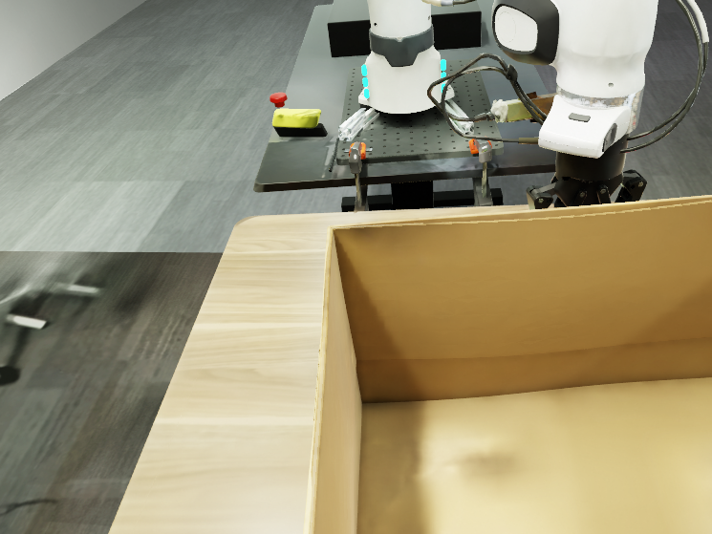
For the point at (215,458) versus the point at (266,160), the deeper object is the point at (266,160).
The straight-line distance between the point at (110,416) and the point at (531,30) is 1484 millimeters.
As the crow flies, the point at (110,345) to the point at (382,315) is 1466 millimeters.
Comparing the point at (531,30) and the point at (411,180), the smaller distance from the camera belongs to the point at (531,30).
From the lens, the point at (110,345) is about 1881 millimeters away.
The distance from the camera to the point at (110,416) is 1667 millimeters.
